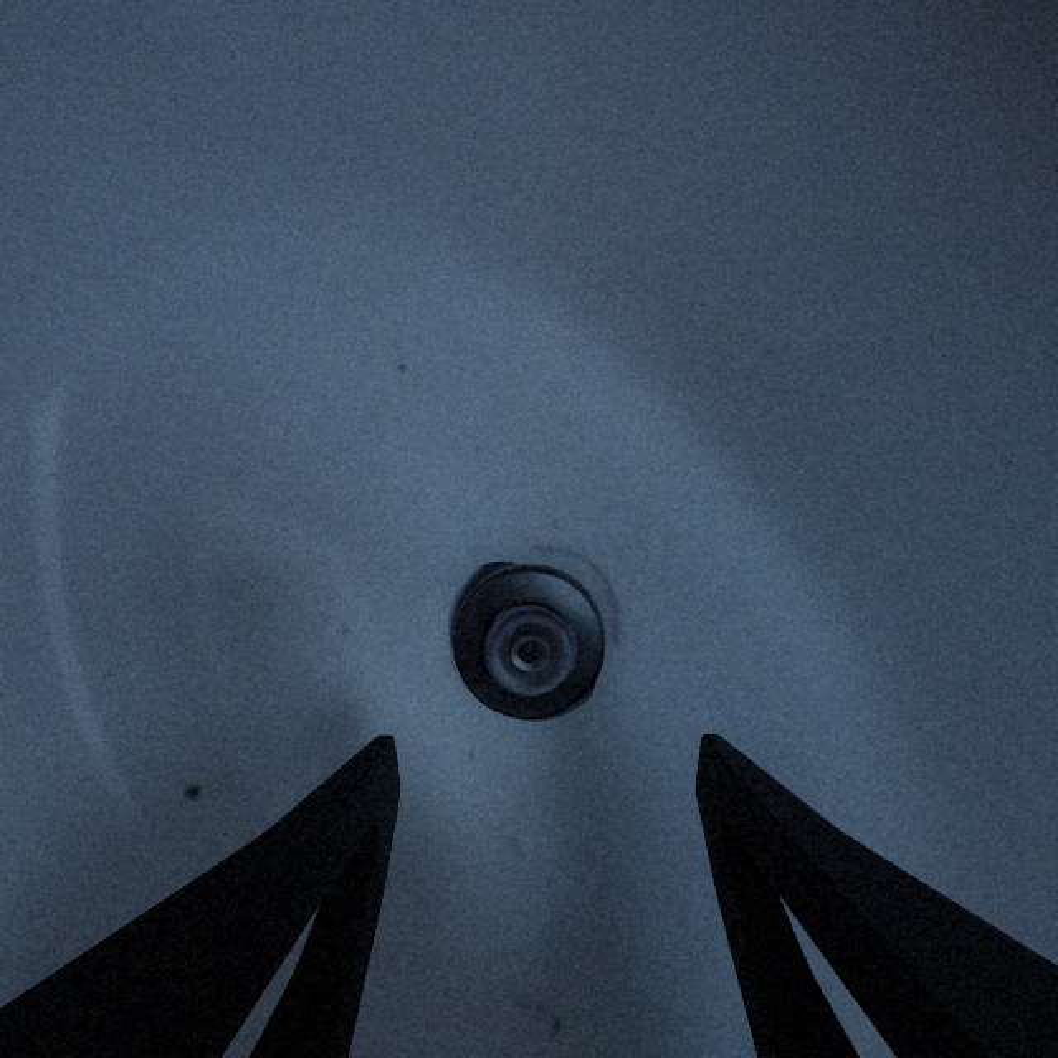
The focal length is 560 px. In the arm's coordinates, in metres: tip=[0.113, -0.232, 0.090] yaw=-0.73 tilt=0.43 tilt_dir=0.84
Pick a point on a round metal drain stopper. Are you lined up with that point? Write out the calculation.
Round metal drain stopper: at (533, 670)
Going straight down, the gripper lands at: (543, 684)
Gap right in the image ≈ -0.003 m
Gap up in the image ≈ 0.004 m
Image right, in the arm's axes = (cos(yaw), sin(yaw)) = (cos(-0.73), sin(-0.73)) = (0.745, -0.667)
Image up, in the arm's axes = (-sin(yaw), cos(yaw)) = (0.667, 0.745)
Move = gap right × image right + gap up × image up = -0.003 × (0.745, -0.667) + 0.004 × (0.667, 0.745) = (0.000, 0.005) m
Goal = tip + move = (0.113, -0.232) + (0.000, 0.005) = (0.113, -0.227) m
Distance to move = √(0.000² + 0.005²) = 0.005 m
Lined up (within 0.02 m)? 0.005 < 0.02, so yes
